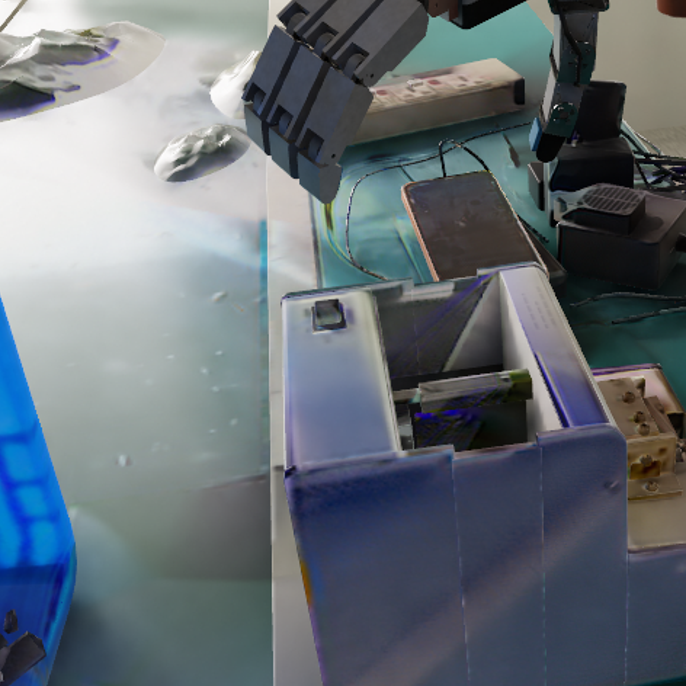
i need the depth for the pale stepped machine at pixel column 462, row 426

43.4 cm.

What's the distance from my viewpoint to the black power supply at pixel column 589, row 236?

71.7 cm.

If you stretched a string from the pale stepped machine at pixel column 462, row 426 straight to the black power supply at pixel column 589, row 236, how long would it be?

32.9 cm.

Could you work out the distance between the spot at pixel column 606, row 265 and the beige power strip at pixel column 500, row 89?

34.7 cm.

